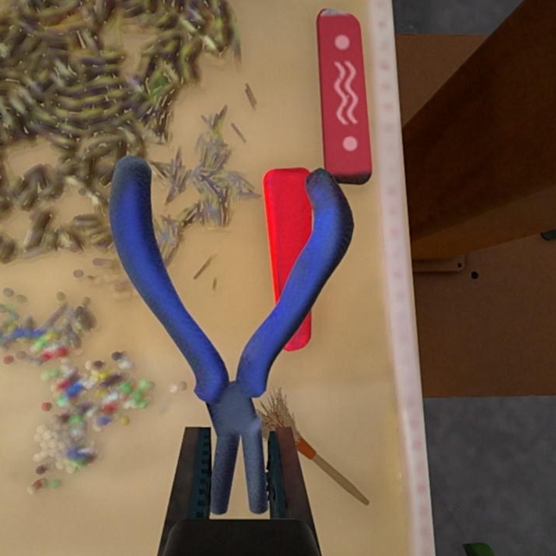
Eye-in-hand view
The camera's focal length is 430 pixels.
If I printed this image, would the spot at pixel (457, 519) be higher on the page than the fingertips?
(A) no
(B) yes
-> A
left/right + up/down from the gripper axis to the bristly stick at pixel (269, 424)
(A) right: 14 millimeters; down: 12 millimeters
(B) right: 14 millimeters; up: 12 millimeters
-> A
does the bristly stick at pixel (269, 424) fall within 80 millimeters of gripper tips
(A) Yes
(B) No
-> A
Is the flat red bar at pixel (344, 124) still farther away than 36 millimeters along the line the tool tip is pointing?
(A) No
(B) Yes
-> B
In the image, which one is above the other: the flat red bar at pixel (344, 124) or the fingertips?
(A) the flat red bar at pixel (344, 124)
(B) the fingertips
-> A
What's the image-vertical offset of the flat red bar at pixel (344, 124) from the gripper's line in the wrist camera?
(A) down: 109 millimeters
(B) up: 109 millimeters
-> B
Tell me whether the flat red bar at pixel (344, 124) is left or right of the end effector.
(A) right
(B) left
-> A
